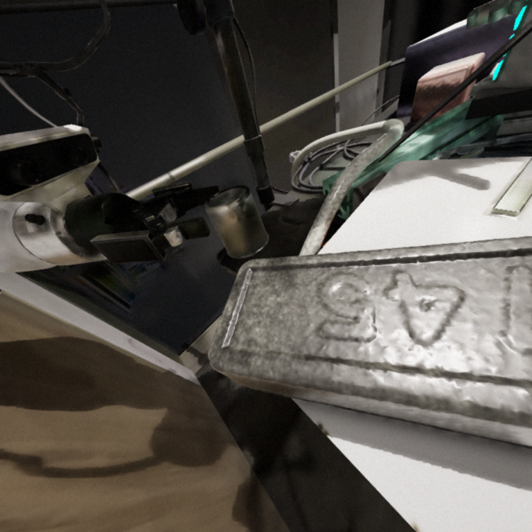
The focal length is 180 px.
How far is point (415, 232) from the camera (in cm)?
10.2
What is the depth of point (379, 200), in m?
0.130
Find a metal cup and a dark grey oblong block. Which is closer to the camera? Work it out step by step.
Metal cup: pixel (240, 205), depth ≈ 18.7 cm
Dark grey oblong block: pixel (476, 307), depth ≈ 4.7 cm
Compare the depths: 4.7 < 18.7
Answer: dark grey oblong block
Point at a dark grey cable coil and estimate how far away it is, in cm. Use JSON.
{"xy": [346, 147], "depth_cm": 39.7}
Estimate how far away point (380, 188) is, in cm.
14.0
